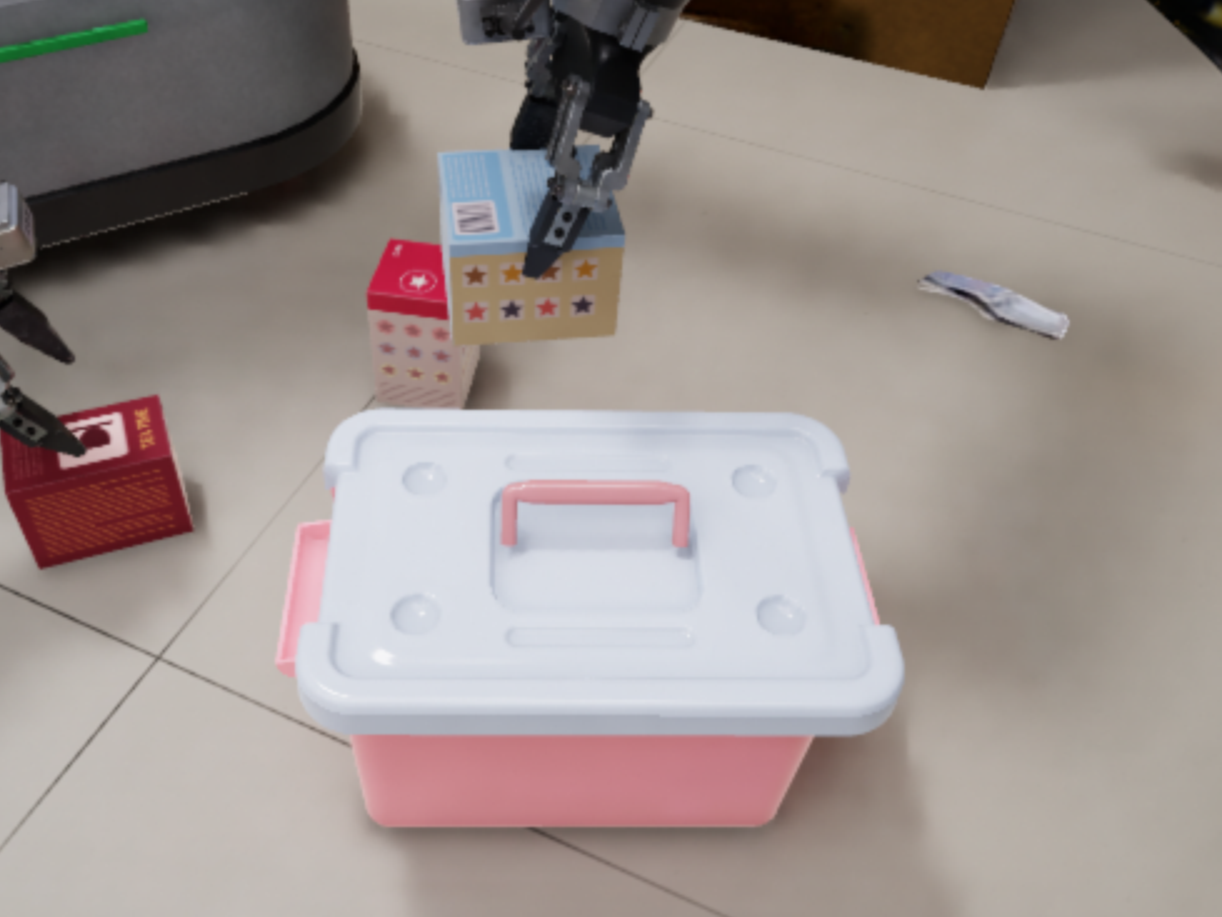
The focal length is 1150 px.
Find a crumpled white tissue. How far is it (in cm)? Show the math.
Location: (1040, 321)
Edge pixels: (922, 278), (1066, 326)
Apparent span = √((1066 - 922)² + (326 - 278)²) = 152 px
Physical span ≈ 12.6 cm
Depth = focal length · physical span / apparent span = 1150 · 12.6 / 152 = 95.3 cm
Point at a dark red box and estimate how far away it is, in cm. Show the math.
Location: (123, 436)
Edge pixels: (10, 502), (177, 460)
Apparent span = √((177 - 10)² + (502 - 460)²) = 172 px
Physical span ≈ 10.5 cm
Depth = focal length · physical span / apparent span = 1150 · 10.5 / 172 = 70.2 cm
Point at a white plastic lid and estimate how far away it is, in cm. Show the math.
Location: (533, 628)
Edge pixels: (325, 572), (861, 572)
Apparent span = 861 - 325 = 536 px
Physical span ≈ 26.4 cm
Depth = focal length · physical span / apparent span = 1150 · 26.4 / 536 = 56.6 cm
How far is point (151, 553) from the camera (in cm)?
79.3
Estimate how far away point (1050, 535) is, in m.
0.826
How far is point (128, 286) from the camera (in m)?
0.993
